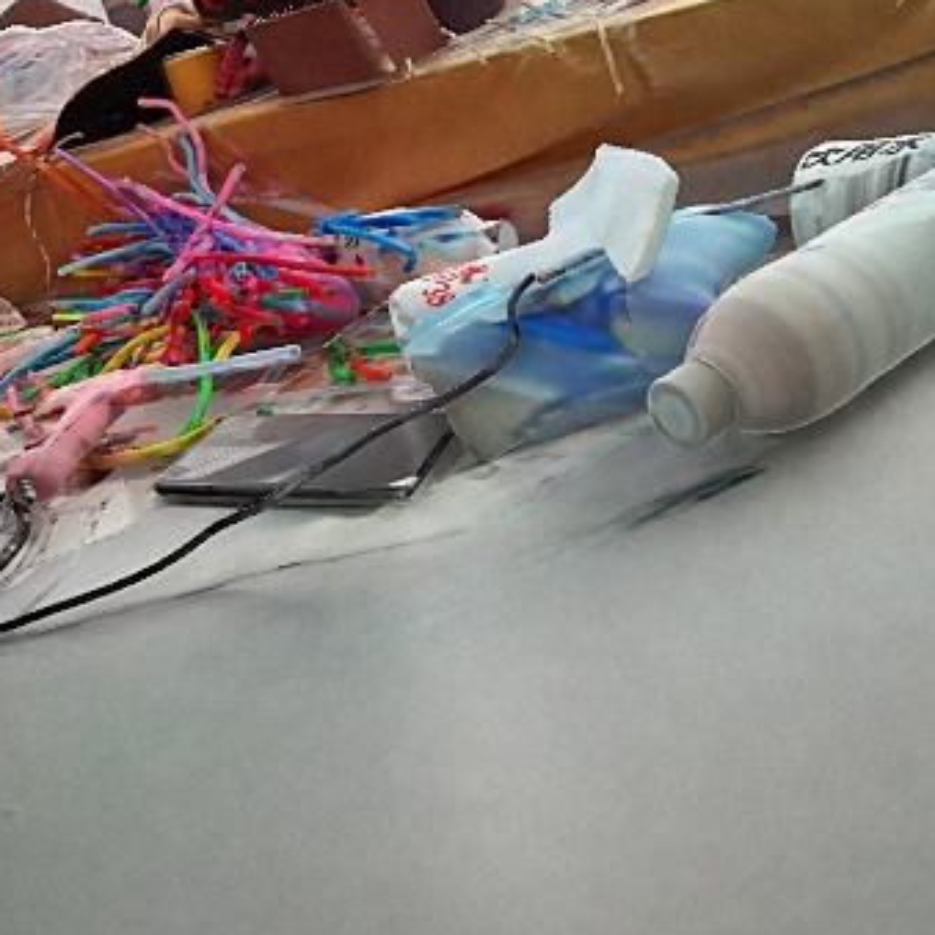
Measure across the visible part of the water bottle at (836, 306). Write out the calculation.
Physical size ≈ 6.0 cm
Edges: (800, 245), (879, 377)
Apparent size = √((879 - 800)² + (377 - 245)²) = 154 px
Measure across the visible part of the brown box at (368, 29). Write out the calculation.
Physical size ≈ 13.2 cm
Edges: (262, 62), (431, 11)
Apparent size = √((431 - 262)² + (62 - 11)²) = 177 px
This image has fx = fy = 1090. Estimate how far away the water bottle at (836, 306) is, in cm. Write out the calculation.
Depth = focal length · physical size / apparent size = 1090 · 6.0 / 154 = 42.5 cm
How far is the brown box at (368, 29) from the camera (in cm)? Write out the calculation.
Depth = focal length · physical size / apparent size = 1090 · 13.2 / 177 = 81.3 cm
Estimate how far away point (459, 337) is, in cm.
48.9
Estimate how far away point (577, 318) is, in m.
0.472
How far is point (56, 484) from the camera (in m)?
0.565
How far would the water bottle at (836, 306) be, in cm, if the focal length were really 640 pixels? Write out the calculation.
Depth = focal length · physical size / apparent size = 640 · 6.0 / 154 = 24.9 cm
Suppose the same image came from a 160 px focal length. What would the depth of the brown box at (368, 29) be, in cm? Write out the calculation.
Depth = focal length · physical size / apparent size = 160 · 13.2 / 177 = 11.9 cm
